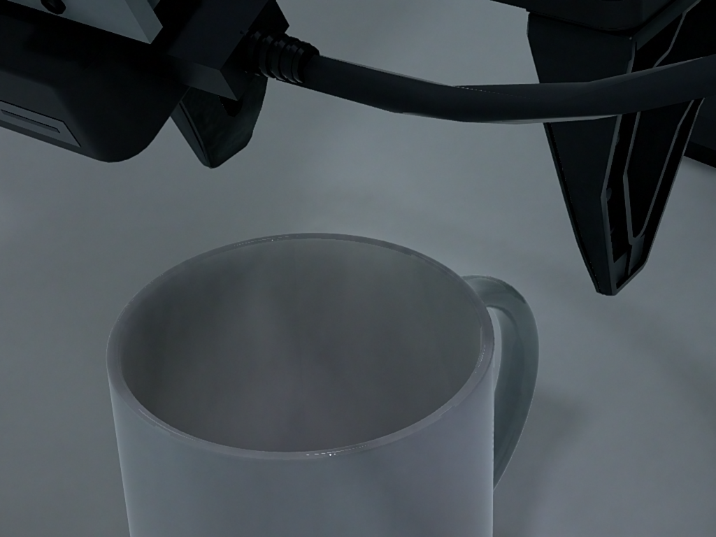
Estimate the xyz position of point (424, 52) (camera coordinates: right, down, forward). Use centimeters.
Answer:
(2.3, -7.4, 77.1)

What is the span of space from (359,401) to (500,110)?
19.8 cm

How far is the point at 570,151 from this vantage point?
0.40 metres

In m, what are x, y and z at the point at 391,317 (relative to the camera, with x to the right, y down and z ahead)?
(0.007, 0.011, 0.504)

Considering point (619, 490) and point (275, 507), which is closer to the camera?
point (275, 507)

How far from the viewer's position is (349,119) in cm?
73.5

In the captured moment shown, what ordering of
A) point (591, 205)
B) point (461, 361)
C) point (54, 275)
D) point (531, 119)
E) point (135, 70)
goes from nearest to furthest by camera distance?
point (531, 119)
point (135, 70)
point (591, 205)
point (461, 361)
point (54, 275)

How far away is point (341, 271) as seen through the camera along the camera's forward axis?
0.50m

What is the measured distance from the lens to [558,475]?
22.78 inches

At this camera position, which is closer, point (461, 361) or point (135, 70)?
point (135, 70)

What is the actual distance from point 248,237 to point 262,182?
0.103 ft

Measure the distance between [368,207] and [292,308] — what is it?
0.18 meters

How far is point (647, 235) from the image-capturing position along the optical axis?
44.6 centimetres

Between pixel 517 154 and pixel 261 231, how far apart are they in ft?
0.29

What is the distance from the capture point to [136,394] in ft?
1.59

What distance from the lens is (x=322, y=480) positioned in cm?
43.7

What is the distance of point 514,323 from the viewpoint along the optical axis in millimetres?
525
